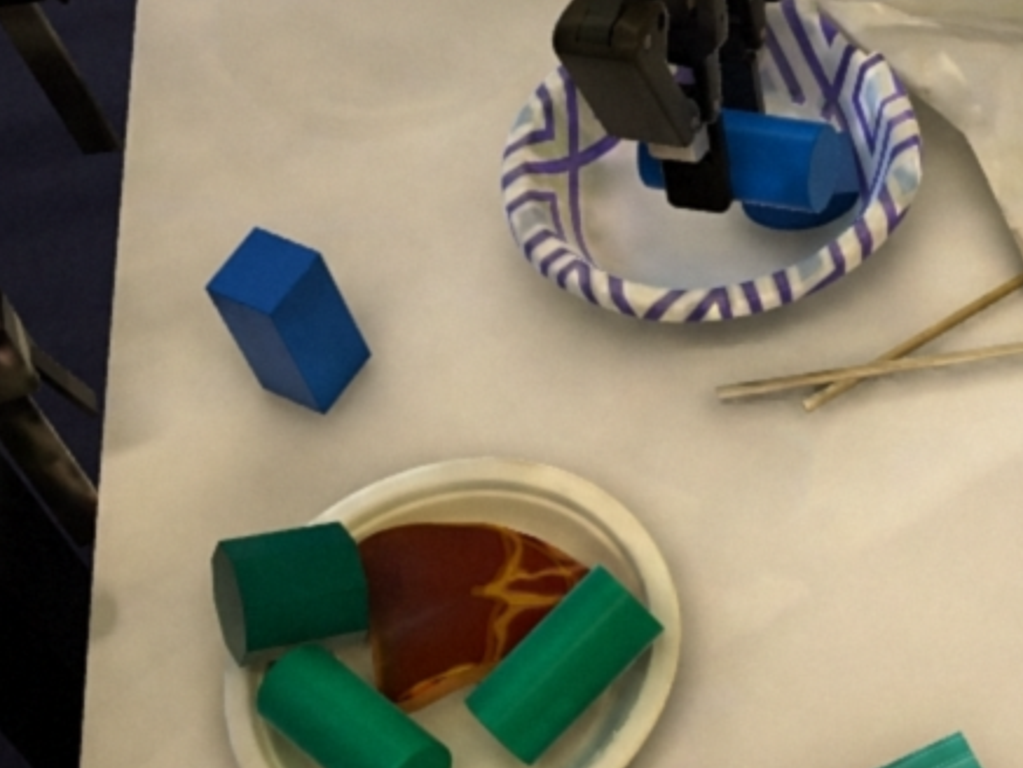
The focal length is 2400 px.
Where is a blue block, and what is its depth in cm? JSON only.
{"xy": [300, 326], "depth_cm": 81.2}
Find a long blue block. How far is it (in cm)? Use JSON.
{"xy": [776, 174], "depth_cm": 76.8}
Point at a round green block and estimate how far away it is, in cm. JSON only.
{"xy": [352, 720], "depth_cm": 73.2}
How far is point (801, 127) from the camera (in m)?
0.769
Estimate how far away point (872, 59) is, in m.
0.850
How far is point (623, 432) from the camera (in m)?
0.819
